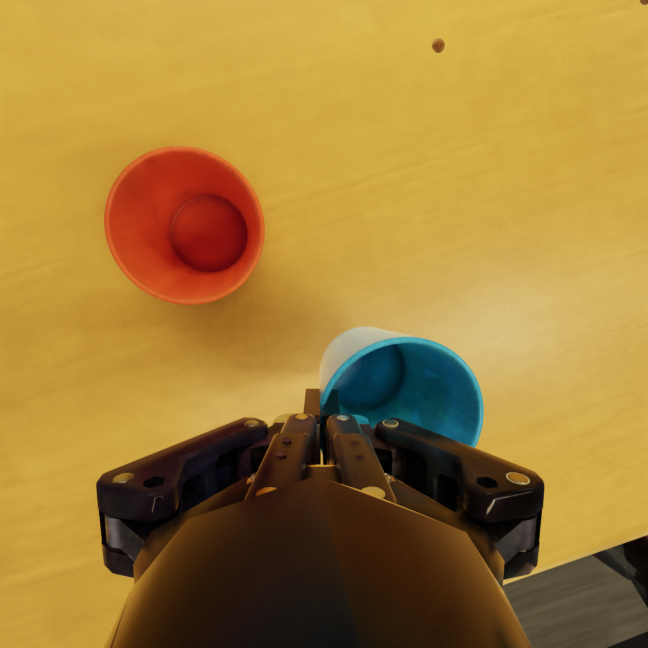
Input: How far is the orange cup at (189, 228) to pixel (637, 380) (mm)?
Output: 388
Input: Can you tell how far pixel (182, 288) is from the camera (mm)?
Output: 234
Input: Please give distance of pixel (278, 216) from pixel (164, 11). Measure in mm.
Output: 144
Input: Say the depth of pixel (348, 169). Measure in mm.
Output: 294
